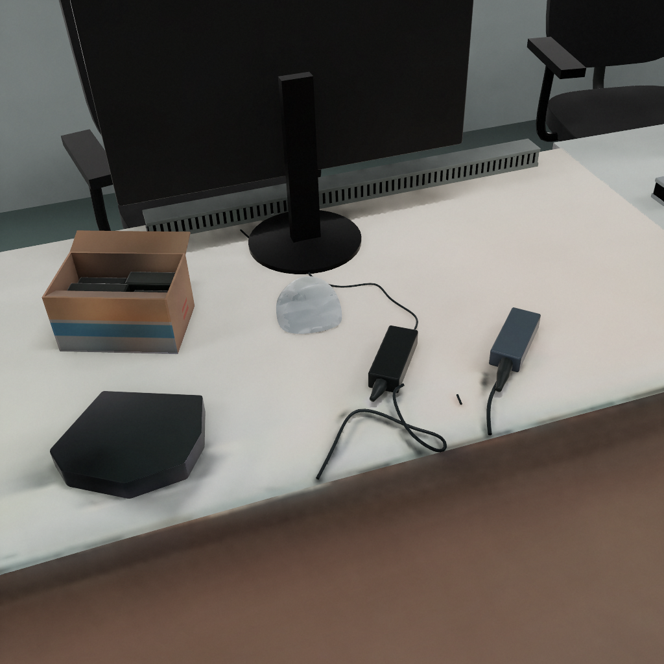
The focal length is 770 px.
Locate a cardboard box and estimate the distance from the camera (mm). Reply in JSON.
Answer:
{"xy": [103, 270], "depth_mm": 1191}

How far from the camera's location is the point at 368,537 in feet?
2.821

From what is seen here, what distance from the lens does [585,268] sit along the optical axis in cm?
127.3

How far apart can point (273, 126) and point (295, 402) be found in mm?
458

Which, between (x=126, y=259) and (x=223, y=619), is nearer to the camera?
(x=223, y=619)

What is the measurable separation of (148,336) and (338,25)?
0.544 meters

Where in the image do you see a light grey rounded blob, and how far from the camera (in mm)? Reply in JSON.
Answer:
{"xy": [299, 307], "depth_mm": 1200}

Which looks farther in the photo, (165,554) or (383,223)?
(383,223)

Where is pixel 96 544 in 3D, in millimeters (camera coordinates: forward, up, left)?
(878, -242, 269)

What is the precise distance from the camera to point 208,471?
957 millimetres

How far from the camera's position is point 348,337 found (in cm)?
115.3

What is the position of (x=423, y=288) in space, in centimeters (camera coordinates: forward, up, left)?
(124.3, 7.0, -14.7)

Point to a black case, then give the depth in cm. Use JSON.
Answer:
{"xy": [141, 441], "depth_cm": 95.9}

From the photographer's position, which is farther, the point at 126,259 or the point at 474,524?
the point at 126,259

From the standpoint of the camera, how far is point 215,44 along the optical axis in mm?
1115

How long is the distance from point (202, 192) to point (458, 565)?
4.735 ft

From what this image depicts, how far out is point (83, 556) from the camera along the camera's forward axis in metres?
0.843

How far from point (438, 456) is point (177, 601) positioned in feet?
1.135

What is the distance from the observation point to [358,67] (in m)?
1.207

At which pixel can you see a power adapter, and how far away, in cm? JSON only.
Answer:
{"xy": [515, 325], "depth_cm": 111.8}

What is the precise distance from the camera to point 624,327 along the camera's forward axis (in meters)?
1.152
